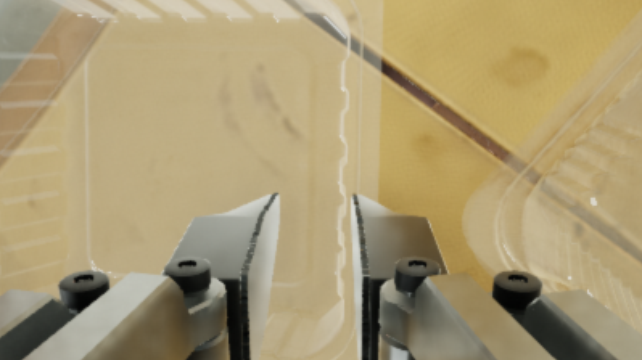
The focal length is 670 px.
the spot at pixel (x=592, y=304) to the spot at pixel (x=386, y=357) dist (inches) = 1.2
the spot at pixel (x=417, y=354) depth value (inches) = 3.3
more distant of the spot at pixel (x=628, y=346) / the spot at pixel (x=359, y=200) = spot at pixel (x=359, y=200)
